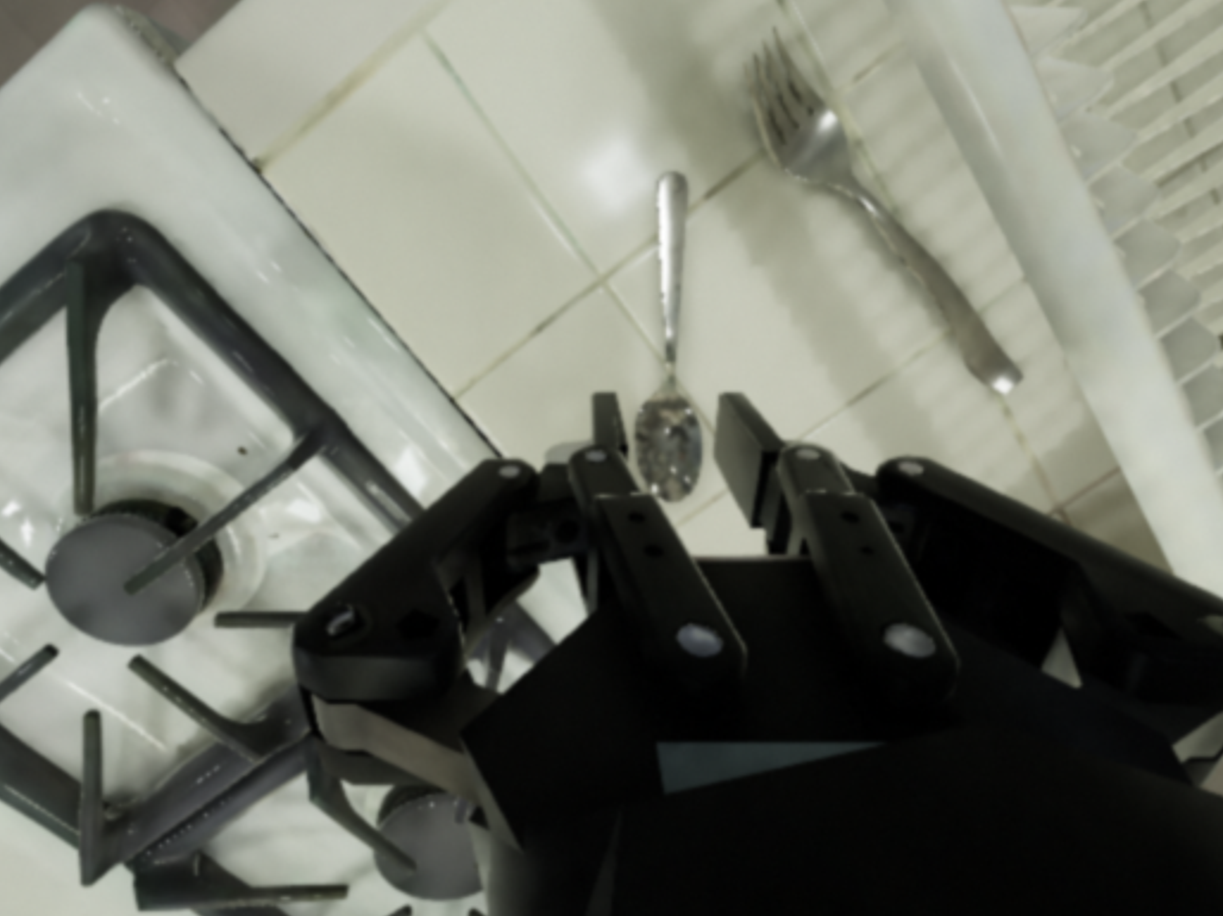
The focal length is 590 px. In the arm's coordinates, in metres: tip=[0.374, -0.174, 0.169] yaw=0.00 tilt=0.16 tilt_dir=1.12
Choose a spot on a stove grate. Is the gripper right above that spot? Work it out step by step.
Stove grate: at (96, 260)
Going straight down, the gripper lands at: (617, 367)
Error right in the picture ≈ -0.191 m
Error up in the picture ≈ 0.046 m
Picture right, in the arm's axes = (cos(yaw), sin(yaw)) = (cos(0.00), sin(0.00)) = (1.000, 0.000)
Picture up, in the arm's axes = (-sin(yaw), cos(yaw)) = (0.000, 1.000)
Move = error right · picture right + error up · picture up = -0.191 · (1.000, 0.000) + 0.046 · (0.000, 1.000) = (-0.191, 0.046) m
Goal = tip + move = (0.374, -0.174) + (-0.191, 0.046) = (0.183, -0.128) m
Length of the move = √((-0.191)² + 0.046²) = 0.196 m
Lined up (within 0.02 m)? 0.196 ≥ 0.02, so no
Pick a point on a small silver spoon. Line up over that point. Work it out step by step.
Small silver spoon: at (679, 460)
Going straight down, the gripper lands at: (617, 367)
Error right in the picture ≈ 0.027 m
Error up in the picture ≈ -0.040 m
Picture right, in the arm's axes = (cos(yaw), sin(yaw)) = (cos(0.00), sin(0.00)) = (1.000, 0.000)
Picture up, in the arm's axes = (-sin(yaw), cos(yaw)) = (0.000, 1.000)
Move = error right · picture right + error up · picture up = 0.027 · (1.000, 0.000) + (-0.040) · (0.000, 1.000) = (0.027, -0.040) m
Goal = tip + move = (0.374, -0.174) + (0.027, -0.040) = (0.401, -0.214) m
Length of the move = √(0.027² + (-0.040)²) = 0.048 m
Lined up before the move (within 0.02 m)? 0.048 ≥ 0.02, so no
